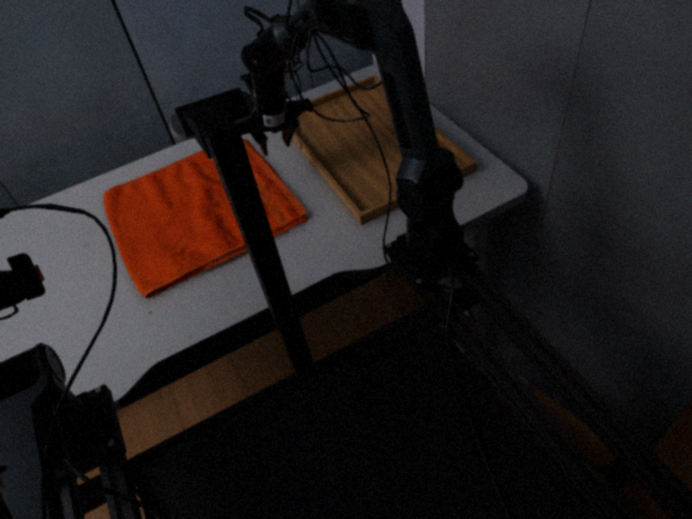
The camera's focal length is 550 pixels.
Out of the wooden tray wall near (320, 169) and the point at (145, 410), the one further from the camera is the point at (145, 410).
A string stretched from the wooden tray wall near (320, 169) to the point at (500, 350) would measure 0.8 metres.
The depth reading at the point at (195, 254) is 1.1 metres.
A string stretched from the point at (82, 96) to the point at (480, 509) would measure 1.2 metres.
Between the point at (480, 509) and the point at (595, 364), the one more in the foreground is the point at (480, 509).
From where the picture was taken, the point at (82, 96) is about 1.3 metres away.
